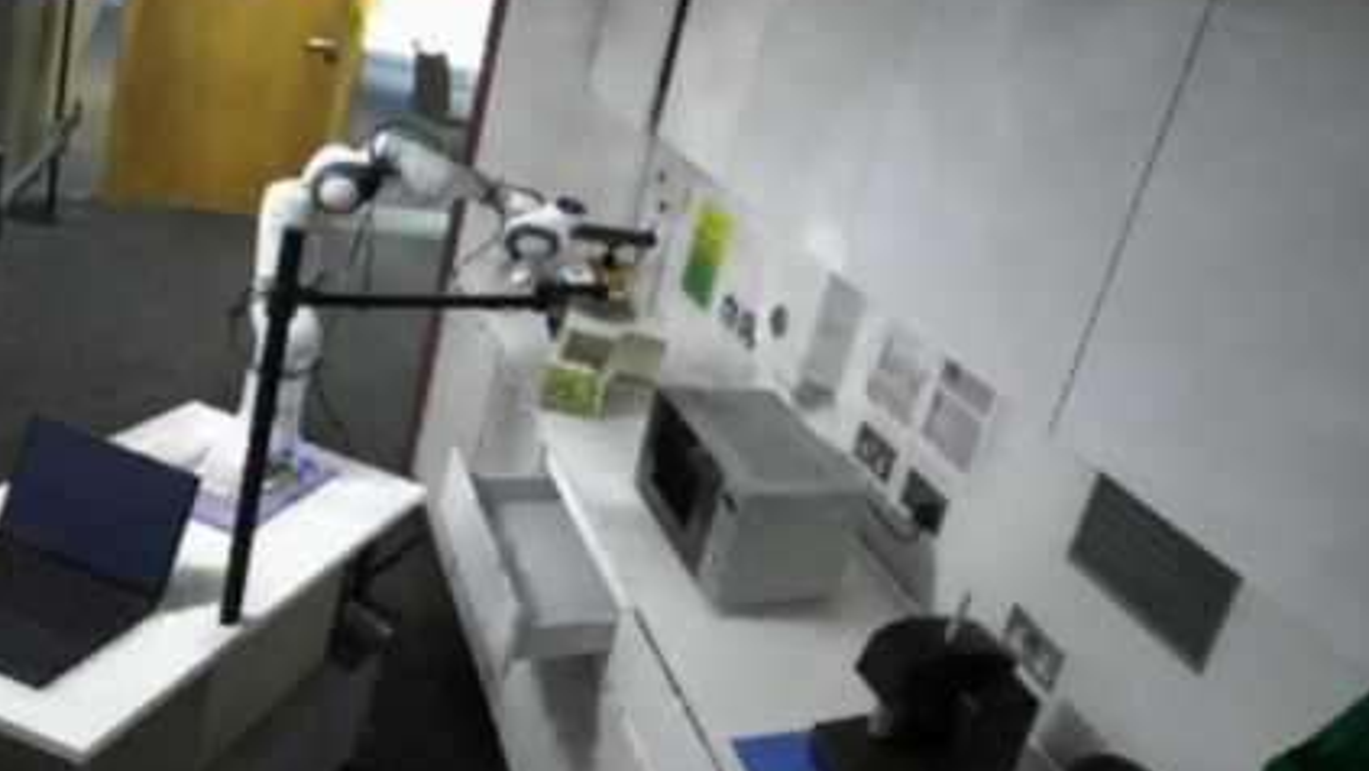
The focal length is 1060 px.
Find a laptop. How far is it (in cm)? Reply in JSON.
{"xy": [85, 490], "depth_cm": 181.7}
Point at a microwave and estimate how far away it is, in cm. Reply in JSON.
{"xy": [710, 471], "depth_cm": 202.9}
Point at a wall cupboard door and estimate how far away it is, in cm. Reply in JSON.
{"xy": [1014, 37], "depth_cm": 168.7}
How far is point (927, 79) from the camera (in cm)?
185.9
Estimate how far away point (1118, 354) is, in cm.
145.7
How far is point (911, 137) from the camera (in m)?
1.88
